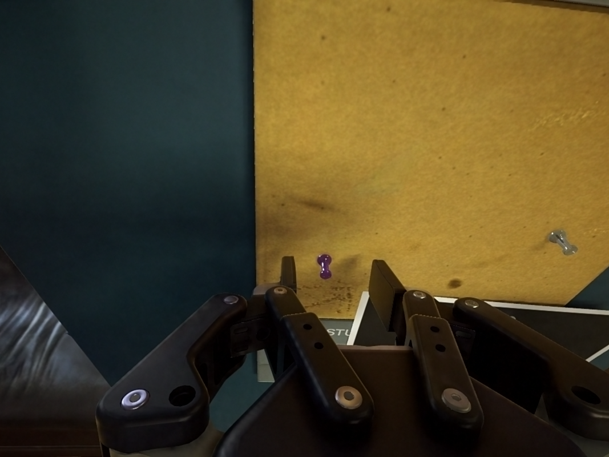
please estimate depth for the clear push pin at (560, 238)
Looks like 175 millimeters.
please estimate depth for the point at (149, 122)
Looks like 144 millimeters.
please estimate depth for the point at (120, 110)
Looks like 140 millimeters.
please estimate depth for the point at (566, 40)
Looks like 114 millimeters.
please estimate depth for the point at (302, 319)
Looks like 97 millimeters.
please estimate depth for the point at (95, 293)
Looks like 225 millimeters.
